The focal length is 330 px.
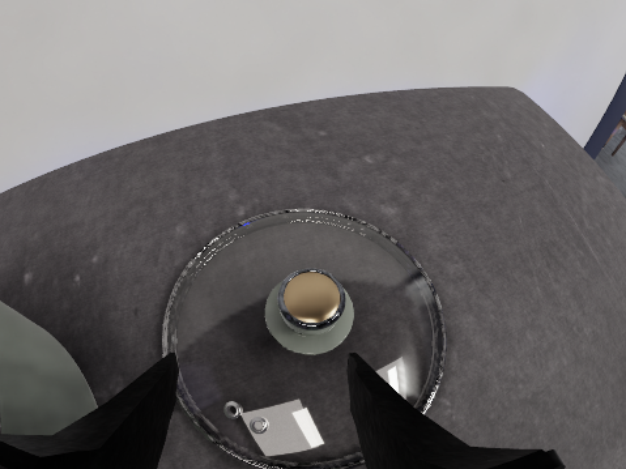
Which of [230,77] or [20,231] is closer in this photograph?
[20,231]

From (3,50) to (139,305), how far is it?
35.8 centimetres

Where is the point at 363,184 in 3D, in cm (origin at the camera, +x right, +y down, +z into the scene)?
(5.8, -5.6, 36.6)

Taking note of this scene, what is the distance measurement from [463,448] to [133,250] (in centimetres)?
31.8

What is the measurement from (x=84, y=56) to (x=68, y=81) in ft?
0.132

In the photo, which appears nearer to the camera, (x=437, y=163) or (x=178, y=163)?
(x=178, y=163)

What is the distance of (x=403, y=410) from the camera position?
86mm

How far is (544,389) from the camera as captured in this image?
9.19 inches

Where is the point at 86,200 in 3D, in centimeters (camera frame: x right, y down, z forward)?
(-27.1, -4.3, 33.0)

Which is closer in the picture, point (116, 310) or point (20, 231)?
point (116, 310)

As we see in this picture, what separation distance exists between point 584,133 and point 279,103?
119.5 centimetres

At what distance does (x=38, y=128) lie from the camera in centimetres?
32.3

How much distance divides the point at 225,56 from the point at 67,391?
0.405 metres

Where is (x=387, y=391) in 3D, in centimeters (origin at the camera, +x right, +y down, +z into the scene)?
(2.5, 5.0, 9.7)

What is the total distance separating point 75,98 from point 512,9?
736mm

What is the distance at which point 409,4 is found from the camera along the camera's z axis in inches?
15.55

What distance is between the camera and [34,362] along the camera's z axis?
13.2 centimetres

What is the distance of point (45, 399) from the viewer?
4.81 inches

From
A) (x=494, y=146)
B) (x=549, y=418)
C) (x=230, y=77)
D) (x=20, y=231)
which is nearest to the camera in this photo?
(x=549, y=418)

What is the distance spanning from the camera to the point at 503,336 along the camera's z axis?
26.6 cm

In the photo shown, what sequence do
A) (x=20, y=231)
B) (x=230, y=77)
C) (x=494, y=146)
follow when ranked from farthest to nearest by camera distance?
(x=494, y=146)
(x=230, y=77)
(x=20, y=231)

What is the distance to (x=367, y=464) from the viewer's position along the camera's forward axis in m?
0.094

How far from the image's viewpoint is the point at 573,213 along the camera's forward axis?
0.375 meters
